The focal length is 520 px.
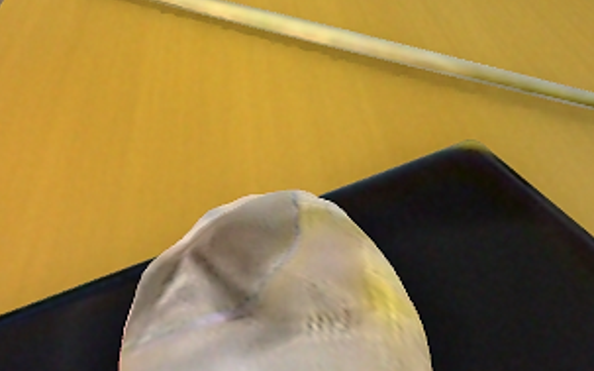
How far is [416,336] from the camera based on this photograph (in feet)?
0.279

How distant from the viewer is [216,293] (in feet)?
0.297

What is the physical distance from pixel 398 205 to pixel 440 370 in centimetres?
4.2

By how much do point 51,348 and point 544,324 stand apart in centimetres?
9.6

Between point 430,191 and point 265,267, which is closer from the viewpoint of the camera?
point 265,267

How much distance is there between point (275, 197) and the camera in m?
0.107

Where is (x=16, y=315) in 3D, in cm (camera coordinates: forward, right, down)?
(10.4, -5.6, 2.6)

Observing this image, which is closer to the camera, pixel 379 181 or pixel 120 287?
pixel 120 287

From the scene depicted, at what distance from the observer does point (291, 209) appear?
10.3 cm

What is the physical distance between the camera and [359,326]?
0.085 metres

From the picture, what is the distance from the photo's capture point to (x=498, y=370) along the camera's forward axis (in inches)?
3.72

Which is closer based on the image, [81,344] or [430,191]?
[81,344]

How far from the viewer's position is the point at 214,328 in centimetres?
8.5

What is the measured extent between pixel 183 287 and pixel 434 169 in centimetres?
7.4

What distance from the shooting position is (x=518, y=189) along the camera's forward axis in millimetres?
129

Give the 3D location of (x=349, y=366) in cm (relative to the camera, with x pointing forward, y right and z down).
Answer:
(8.0, 0.8, 2.8)

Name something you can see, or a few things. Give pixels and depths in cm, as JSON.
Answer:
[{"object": "stick", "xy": [491, 75], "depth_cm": 17.6}]

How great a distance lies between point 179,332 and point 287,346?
0.018 m
